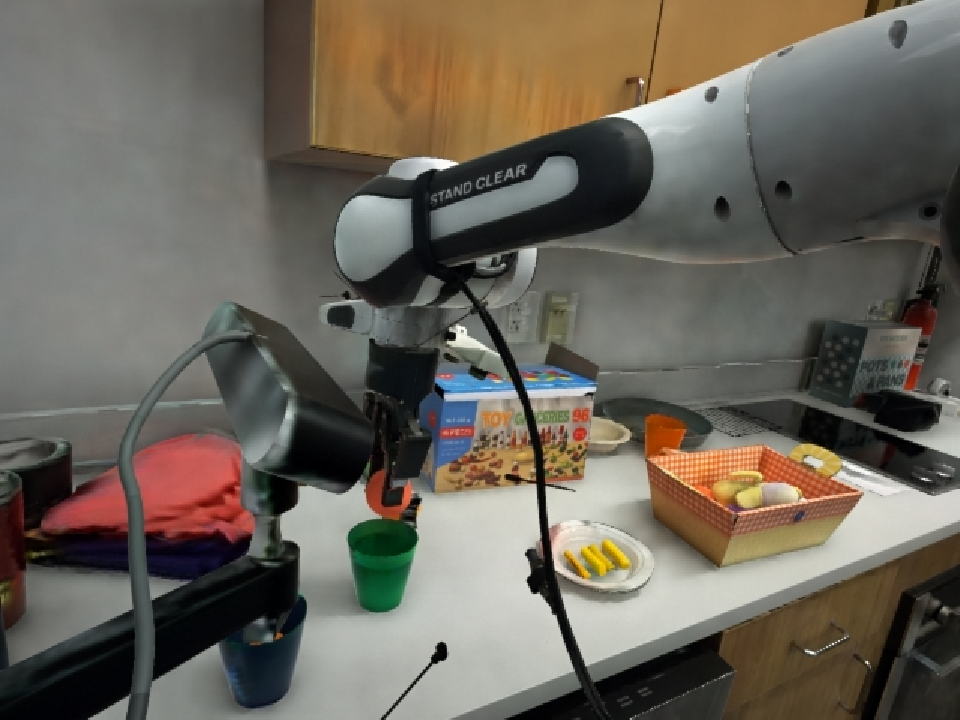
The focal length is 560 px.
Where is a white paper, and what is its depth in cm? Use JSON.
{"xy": [852, 474], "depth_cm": 114.9}
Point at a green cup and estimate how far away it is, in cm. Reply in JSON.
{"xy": [371, 551], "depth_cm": 67.5}
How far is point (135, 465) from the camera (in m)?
0.802
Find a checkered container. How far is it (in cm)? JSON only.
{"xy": [746, 528], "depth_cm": 75.3}
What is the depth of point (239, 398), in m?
0.225
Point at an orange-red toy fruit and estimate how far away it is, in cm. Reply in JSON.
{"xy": [377, 491], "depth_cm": 60.5}
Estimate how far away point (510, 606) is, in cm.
66.7
